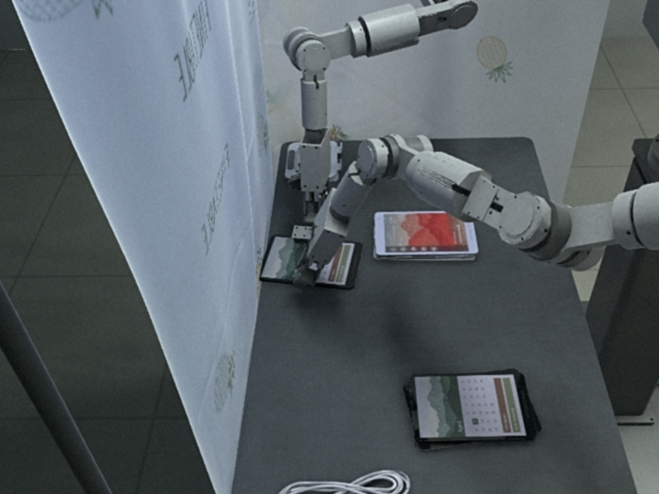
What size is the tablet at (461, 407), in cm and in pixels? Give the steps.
True size ≈ 19.3 cm
Opposite edges: (411, 408), (530, 406)
Size in the image = √((530 − 411)² + (408 − 406)²) = 119 px
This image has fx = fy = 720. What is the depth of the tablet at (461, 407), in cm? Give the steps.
Depth = focal length × true size / size in the image = 720 × 19.3 / 119 = 116.8 cm
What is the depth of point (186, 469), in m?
1.960
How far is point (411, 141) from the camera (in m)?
1.079
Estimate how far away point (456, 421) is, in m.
1.138
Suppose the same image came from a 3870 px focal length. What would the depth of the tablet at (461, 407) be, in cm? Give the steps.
Depth = focal length × true size / size in the image = 3870 × 19.3 / 119 = 627.7 cm
